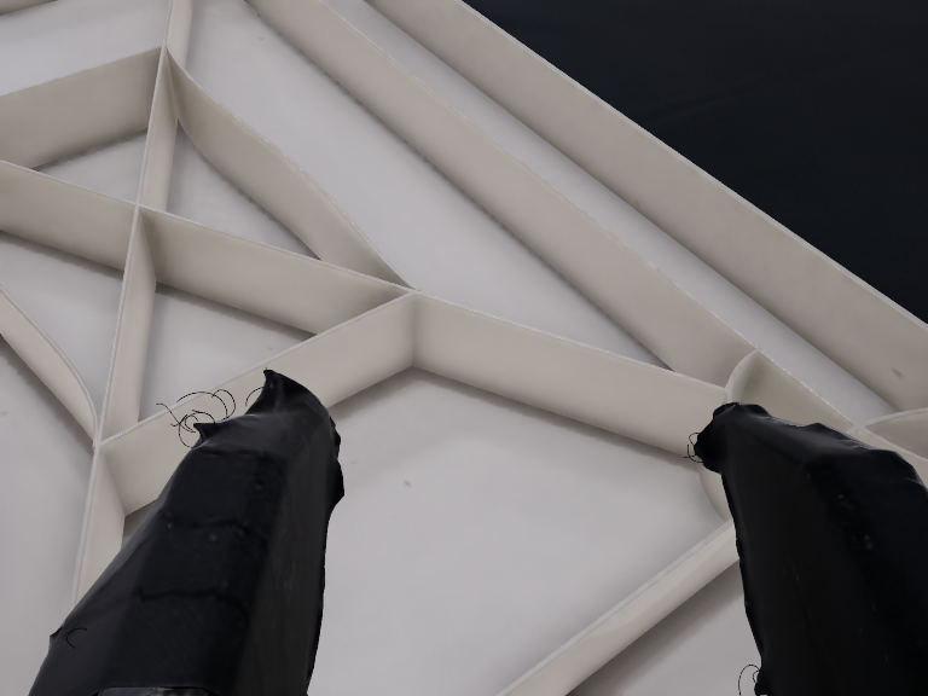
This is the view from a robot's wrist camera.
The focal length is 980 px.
Question: By how much should the gripper move forward to bring its tips level with the spot at <903, 214>? Tell me briefly.
Answer: 31.1 centimetres or so.

Question: My fingers vs the spot at <903, 214>: how far apart, left to right? Tell me briefly.
Answer: Around 19.4 centimetres right.

Question: how far is the spot at <614, 244> in front of gripper along the direction its pointing
Tell me briefly.
Answer: Around 22.7 centimetres to go.

Question: How much further along its pointing direction must the tool tip go to reach the level of the spot at <882, 220>? Tell me briefly.
Answer: Approx. 30.6 centimetres.

Question: Left or right of the claw is the spot at <882, 220>? Tell me briefly.
Answer: right

